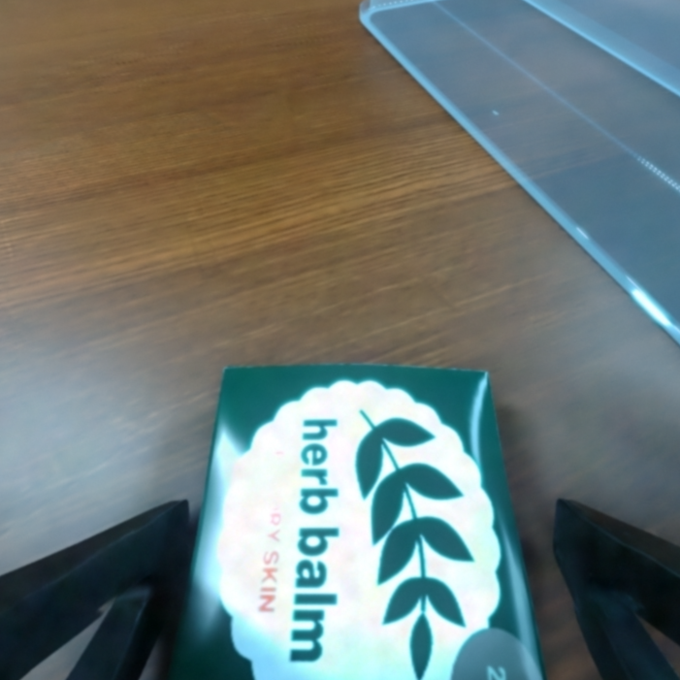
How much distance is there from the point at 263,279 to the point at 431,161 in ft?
0.313

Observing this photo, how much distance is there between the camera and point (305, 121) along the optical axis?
0.166m

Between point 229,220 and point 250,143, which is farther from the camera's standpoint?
point 250,143

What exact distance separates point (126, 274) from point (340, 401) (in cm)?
9.9

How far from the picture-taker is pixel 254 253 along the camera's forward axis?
131 mm

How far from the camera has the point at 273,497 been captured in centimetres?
7.2

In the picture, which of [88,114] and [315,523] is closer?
[315,523]

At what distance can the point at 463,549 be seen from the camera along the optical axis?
0.067 meters

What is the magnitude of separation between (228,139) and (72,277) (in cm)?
9.1

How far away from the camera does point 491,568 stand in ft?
0.216

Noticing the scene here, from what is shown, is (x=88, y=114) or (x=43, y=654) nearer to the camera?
(x=43, y=654)

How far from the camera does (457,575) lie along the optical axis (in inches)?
2.59

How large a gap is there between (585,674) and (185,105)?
0.827 feet

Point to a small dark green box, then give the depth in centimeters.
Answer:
(407, 633), 6.3 centimeters

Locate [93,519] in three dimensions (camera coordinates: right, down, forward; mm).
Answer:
(-61, 43, 97)

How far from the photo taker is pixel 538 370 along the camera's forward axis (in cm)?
10.8

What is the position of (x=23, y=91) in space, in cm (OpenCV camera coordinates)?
(-16.6, -13.4, 18.2)

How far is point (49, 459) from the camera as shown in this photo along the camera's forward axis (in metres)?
0.104
